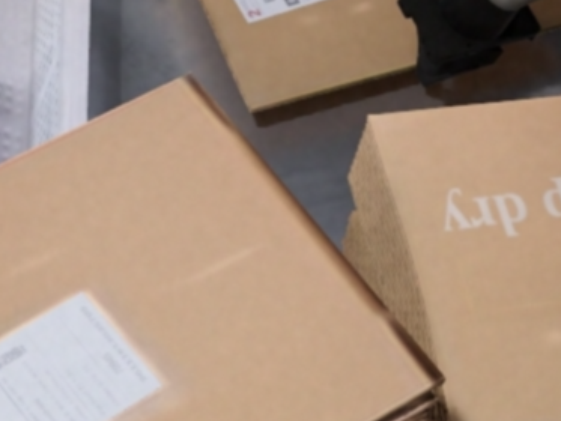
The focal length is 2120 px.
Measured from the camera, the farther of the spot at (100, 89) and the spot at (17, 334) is the spot at (100, 89).
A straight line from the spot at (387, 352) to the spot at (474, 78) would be 0.61 m long.
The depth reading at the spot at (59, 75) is 1.59 m.
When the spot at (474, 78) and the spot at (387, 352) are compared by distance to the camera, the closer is the spot at (387, 352).
